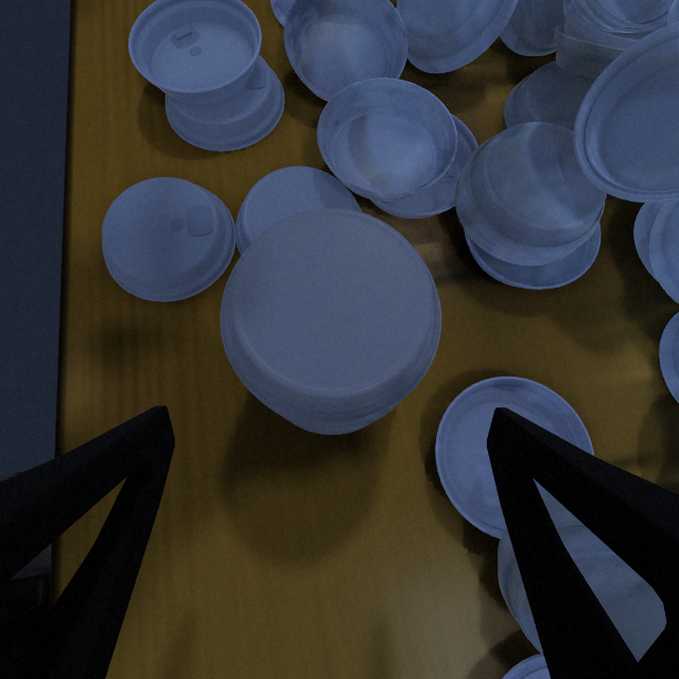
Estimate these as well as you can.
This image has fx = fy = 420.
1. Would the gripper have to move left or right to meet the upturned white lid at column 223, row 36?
For the upturned white lid at column 223, row 36, it's left.
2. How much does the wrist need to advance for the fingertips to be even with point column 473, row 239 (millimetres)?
157 mm.
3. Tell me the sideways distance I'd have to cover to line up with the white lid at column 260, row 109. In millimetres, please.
Close to 49 mm to the left.
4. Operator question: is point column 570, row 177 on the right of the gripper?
Yep
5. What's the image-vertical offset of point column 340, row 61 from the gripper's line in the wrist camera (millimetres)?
101 mm up in the wrist view.
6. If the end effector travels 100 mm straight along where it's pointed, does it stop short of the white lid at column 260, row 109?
Yep
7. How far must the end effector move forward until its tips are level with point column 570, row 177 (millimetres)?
155 mm ahead.
